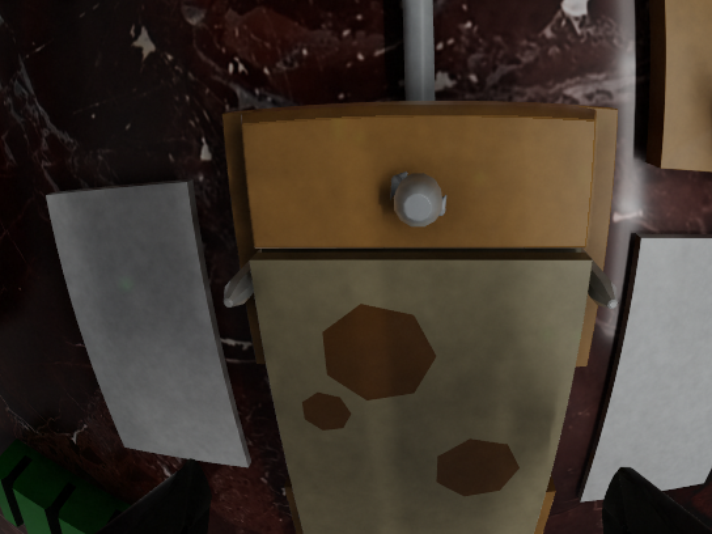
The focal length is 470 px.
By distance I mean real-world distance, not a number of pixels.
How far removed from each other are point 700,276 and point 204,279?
19.5cm

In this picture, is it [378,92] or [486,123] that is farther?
[378,92]

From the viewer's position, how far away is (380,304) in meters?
0.10

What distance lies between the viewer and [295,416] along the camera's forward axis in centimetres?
12.0

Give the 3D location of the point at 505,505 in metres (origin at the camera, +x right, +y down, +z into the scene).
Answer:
(0.044, 0.072, 0.123)

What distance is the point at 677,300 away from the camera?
153mm

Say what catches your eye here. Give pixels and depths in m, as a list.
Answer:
- white board [131,313]: 0.190 m
- flower press [327,178]: 0.094 m
- spotted board [401,433]: 0.117 m
- slotted green block [45,499]: 0.230 m

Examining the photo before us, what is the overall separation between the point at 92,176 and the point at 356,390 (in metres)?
0.14

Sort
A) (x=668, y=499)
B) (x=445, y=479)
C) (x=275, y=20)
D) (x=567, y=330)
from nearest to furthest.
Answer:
1. (x=668, y=499)
2. (x=567, y=330)
3. (x=445, y=479)
4. (x=275, y=20)

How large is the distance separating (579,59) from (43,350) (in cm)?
28.3

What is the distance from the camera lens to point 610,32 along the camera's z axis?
127 millimetres

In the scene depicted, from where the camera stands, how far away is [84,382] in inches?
8.67

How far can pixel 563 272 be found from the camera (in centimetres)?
9.5

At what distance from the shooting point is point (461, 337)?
10.4cm

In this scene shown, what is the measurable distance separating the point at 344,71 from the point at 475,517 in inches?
5.85

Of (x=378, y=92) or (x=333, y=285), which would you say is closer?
(x=333, y=285)

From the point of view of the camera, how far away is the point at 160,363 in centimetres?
19.8

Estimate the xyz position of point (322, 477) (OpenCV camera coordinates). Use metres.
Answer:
(-0.010, 0.061, 0.127)
